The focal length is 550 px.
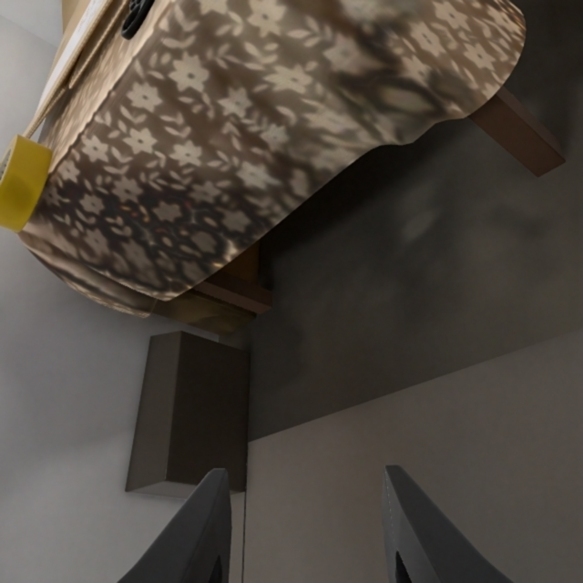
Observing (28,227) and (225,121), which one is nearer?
(225,121)

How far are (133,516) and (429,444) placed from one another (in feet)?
1.717

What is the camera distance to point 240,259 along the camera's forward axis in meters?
1.078

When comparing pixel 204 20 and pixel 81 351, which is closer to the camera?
pixel 204 20

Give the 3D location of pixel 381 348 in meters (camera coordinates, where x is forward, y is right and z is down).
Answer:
(0.769, 0.126, 0.080)

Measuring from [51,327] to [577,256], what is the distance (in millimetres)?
786

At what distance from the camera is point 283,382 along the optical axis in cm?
91.6

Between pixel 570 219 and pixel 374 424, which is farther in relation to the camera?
pixel 374 424

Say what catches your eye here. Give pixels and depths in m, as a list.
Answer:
- low box (197, 394): 0.908 m
- brown cardboard box (83, 32): 0.737 m
- black handled scissors (144, 6): 0.513 m

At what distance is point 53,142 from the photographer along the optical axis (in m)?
0.723

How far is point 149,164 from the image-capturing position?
0.624 metres

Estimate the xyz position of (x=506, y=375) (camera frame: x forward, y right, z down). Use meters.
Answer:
(0.609, 0.240, 0.094)

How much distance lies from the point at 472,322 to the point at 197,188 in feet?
1.207

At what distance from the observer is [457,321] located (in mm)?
684

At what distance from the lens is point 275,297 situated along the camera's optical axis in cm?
101.9

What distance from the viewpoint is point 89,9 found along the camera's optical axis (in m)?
0.756

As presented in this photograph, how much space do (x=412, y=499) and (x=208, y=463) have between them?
83.5cm

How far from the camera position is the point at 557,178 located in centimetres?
64.1
